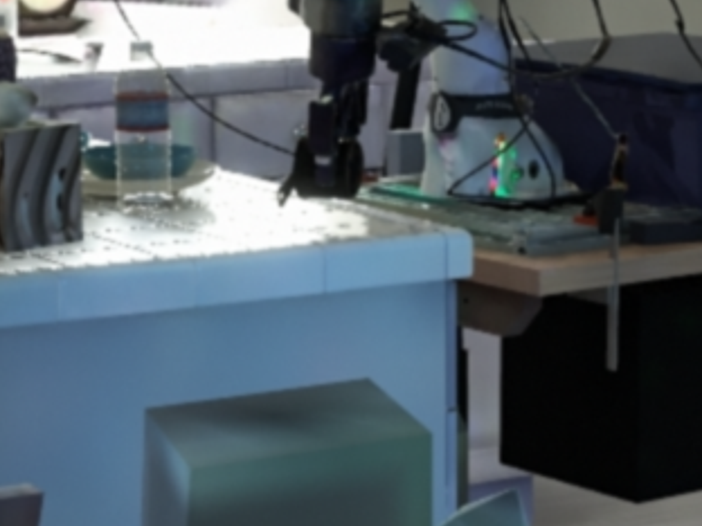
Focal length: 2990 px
depth of the clear water bottle at <149, 122>
I need it in centimeters.
Answer: 343 centimeters
Depth check: is pixel <167, 237> in front of pixel <205, 135> from the camera's point of view? (yes/no)
Answer: Yes
Depth of pixel <318, 259> from the viewer (centimeters)?
Answer: 322 centimeters
How far away does pixel <23, 57> sit from the point where this was shot (centimeters)?
Answer: 530 centimeters
Is the camera more than 900 centimeters away from pixel <628, 425>? (yes/no)
Answer: No
I'd like the distance from the camera to pixel <561, 48>. I need it in centimeters.
Answer: 443 centimeters
How far off is pixel <592, 331> from whoever took this picture (centimeters)?
Answer: 417 centimeters
